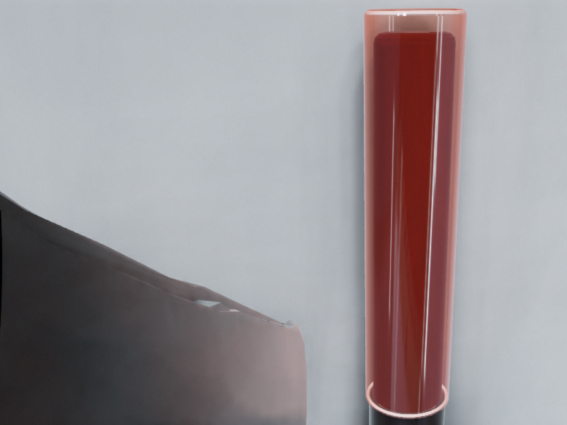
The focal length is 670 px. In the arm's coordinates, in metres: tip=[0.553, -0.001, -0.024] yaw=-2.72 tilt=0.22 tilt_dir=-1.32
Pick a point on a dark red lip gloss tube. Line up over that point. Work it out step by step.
Dark red lip gloss tube: pixel (397, 101)
Going straight down, the gripper lands at: (431, 243)
Offset right in the image ~ -0.006 m
Offset up in the image ~ 0.021 m
Image right, in the arm's axes = (cos(yaw), sin(yaw)) = (cos(-2.72), sin(-2.72)) = (-0.912, -0.409)
Image up, in the arm's axes = (-sin(yaw), cos(yaw)) = (0.409, -0.912)
Move = offset right * image right + offset up * image up = -0.006 * (-0.912, -0.409) + 0.021 * (0.409, -0.912) = (0.014, -0.017) m
Target = tip + move = (0.553, -0.001) + (0.014, -0.017) = (0.567, -0.018) m
Distance to move = sqrt(0.014**2 + (-0.017)**2) = 0.022 m
Lined up to begin with (within 0.02 m)? 0.022 >= 0.02, so no
